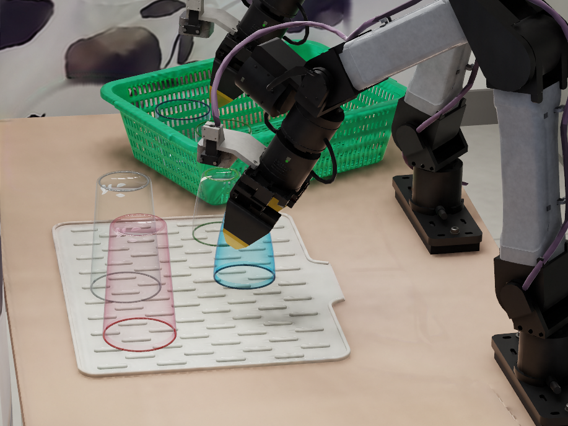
1. What's the depth to the transparent pink cup located at <132, 286> (m)? No need to be exact. Reply in plain English.
Its depth is about 2.7 m.
2. what depth is pixel <463, 377> at
I need it in m. No need to be exact. Reply in plain English.
Maybe 2.7 m.
3. Give the depth of the green basket located at <113, 89> relative to the camera. I need it in m. No need to be exact. Reply in plain English.
About 3.2 m.
4. How far does pixel <222, 44> lie from the point of view of this shot (m)? No need to be exact. Reply in plain English.
Depth: 3.1 m.
5. Work out how far pixel <400, 61> is from the camera's viewpoint. I need it in m. No need to be exact. Reply in plain English.
It's 2.6 m away.
6. Which of the two, pixel <196, 396> or pixel <179, 193>, is further from the camera? Reply in plain English.
That would be pixel <179, 193>.
